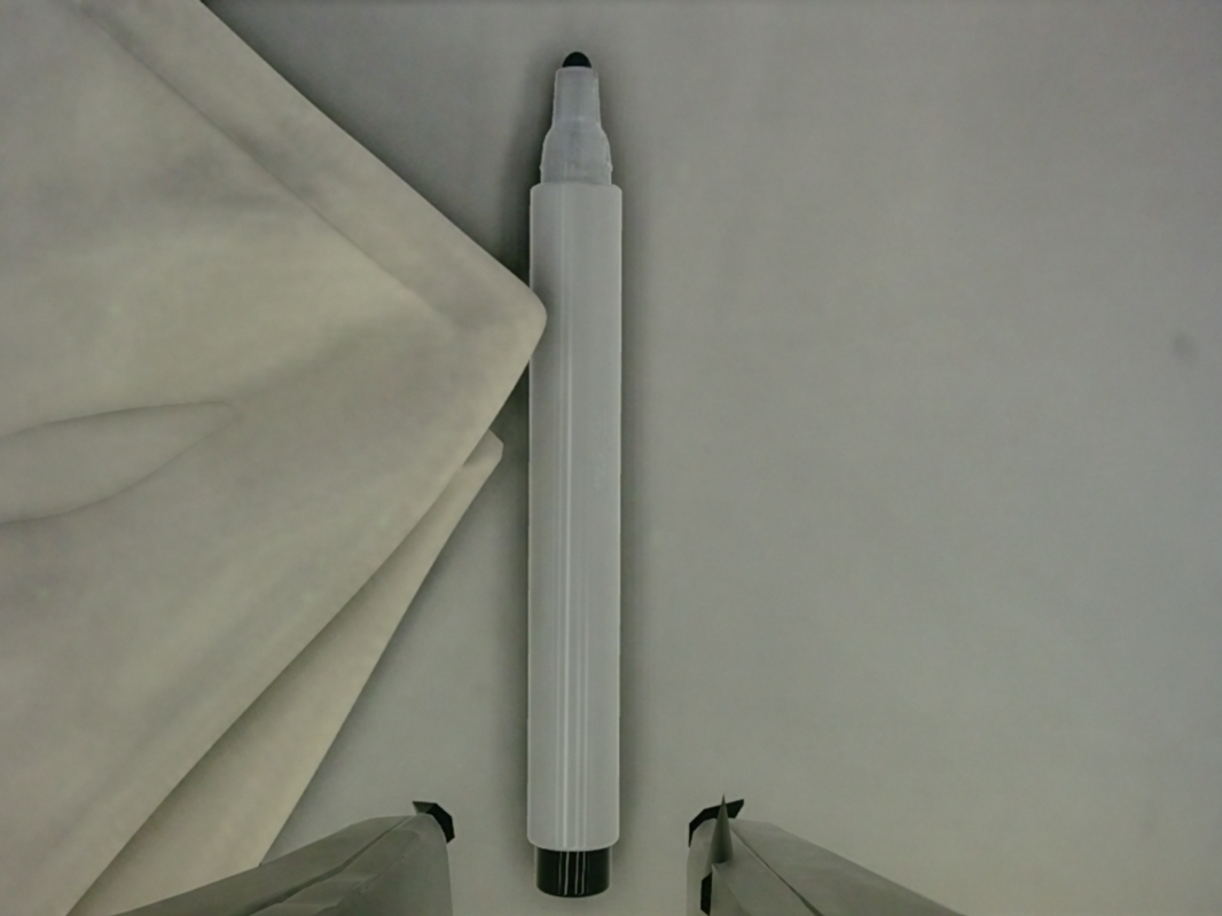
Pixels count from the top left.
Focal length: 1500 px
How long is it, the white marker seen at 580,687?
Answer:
85 millimeters.
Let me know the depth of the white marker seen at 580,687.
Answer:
149 millimeters.
